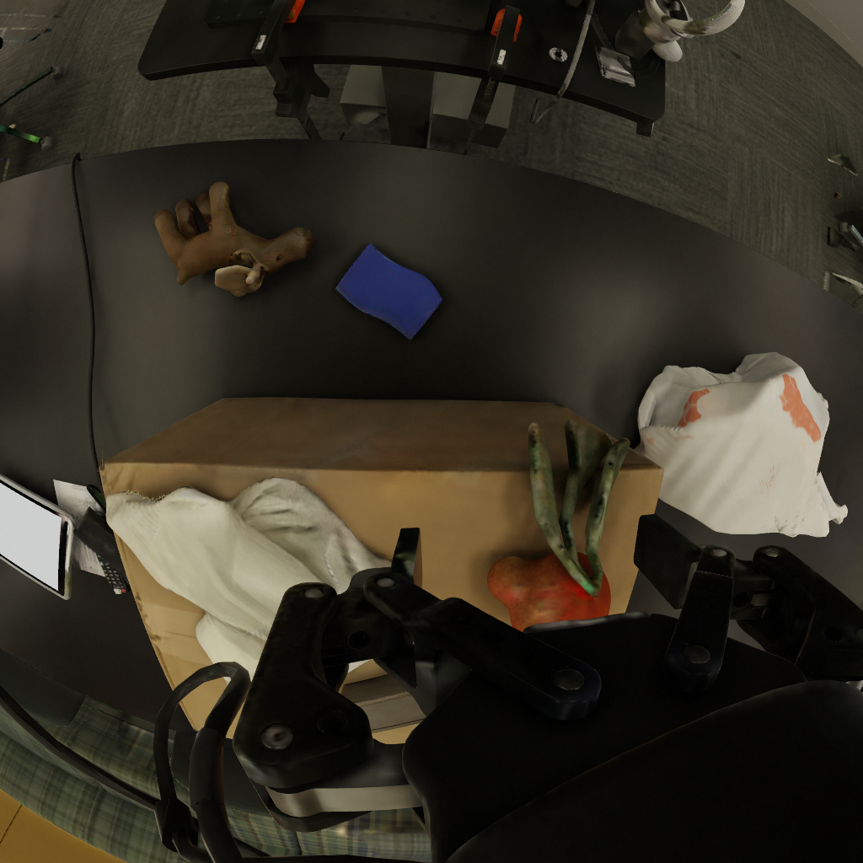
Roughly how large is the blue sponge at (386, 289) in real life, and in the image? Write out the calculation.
Physical span ≈ 11.6 cm
Edge pixels: (349, 267), (430, 316)
Apparent span = √((430 - 349)² + (316 - 267)²) = 95 px
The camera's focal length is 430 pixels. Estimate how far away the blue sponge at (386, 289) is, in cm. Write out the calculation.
Depth = focal length · physical span / apparent span = 430 · 11.6 / 95 = 52.5 cm
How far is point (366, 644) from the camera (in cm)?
10.2
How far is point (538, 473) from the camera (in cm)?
27.8
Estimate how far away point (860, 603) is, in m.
0.770
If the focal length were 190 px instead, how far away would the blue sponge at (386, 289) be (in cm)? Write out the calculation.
Depth = focal length · physical span / apparent span = 190 · 11.6 / 95 = 23.2 cm
